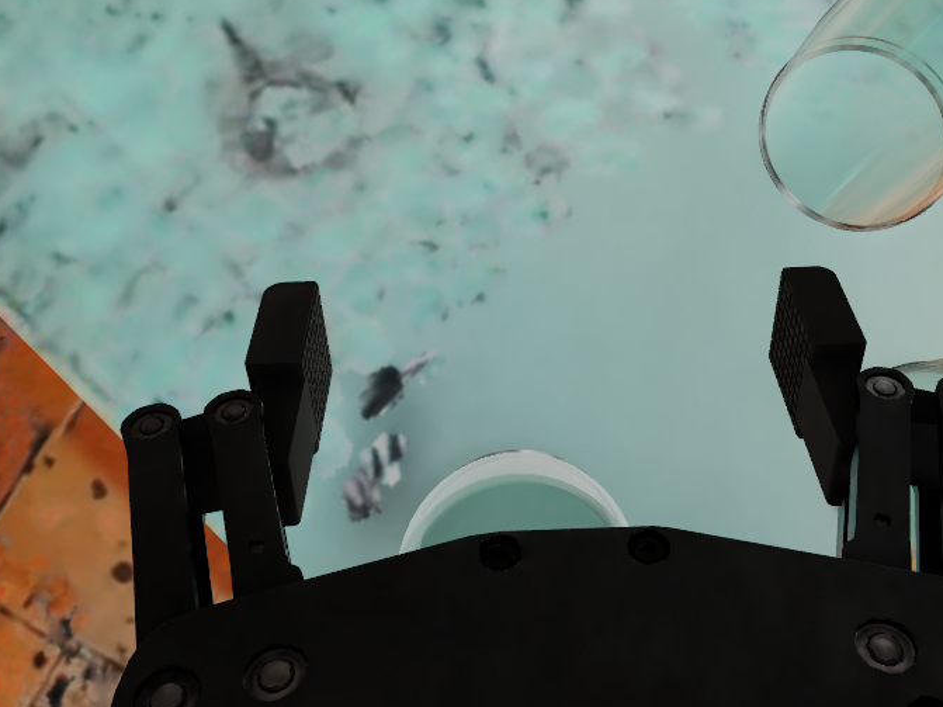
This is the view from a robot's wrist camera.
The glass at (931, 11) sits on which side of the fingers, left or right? right
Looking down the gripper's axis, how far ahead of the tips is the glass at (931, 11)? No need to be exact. roughly 4 inches
